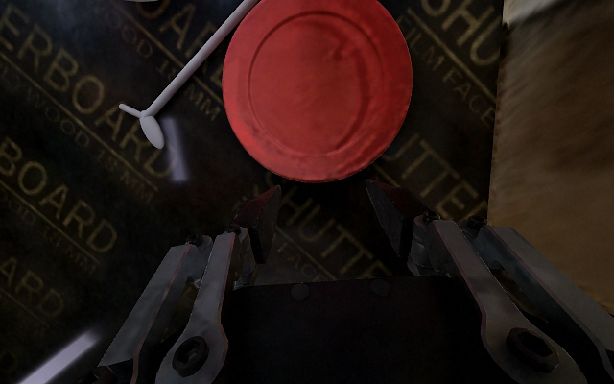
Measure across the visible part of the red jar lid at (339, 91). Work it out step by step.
True size: about 12.5 cm
Edge pixels: (222, 91), (411, 91)
Size in pixels = 411 - 222 = 189 px
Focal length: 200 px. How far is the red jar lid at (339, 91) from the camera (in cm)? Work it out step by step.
Depth = focal length * true size / size in pixels = 200 * 12.5 / 189 = 13.2 cm
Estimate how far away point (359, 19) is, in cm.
12.4
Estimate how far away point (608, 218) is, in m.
0.095
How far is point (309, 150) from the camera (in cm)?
13.8
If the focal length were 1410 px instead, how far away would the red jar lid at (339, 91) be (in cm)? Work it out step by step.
Depth = focal length * true size / size in pixels = 1410 * 12.5 / 189 = 93.3 cm
